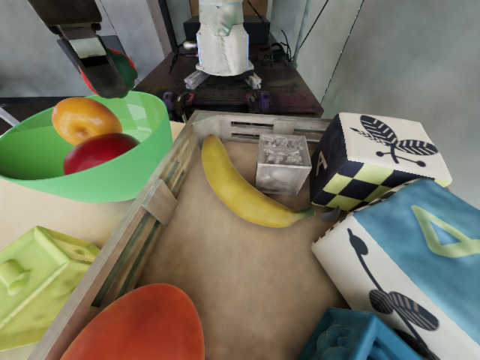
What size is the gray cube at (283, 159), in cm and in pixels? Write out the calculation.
True size ≈ 7.3 cm
Opposite edges: (281, 194), (286, 135)
Apparent size = √((286 − 281)² + (194 − 135)²) = 59 px
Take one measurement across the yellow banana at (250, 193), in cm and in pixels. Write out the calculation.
True size ≈ 13.3 cm
Opposite edges: (201, 157), (292, 223)
Apparent size = √((292 − 201)² + (223 − 157)²) = 112 px
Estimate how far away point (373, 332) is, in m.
0.078
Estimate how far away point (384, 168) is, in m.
0.117
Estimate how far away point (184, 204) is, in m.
0.185
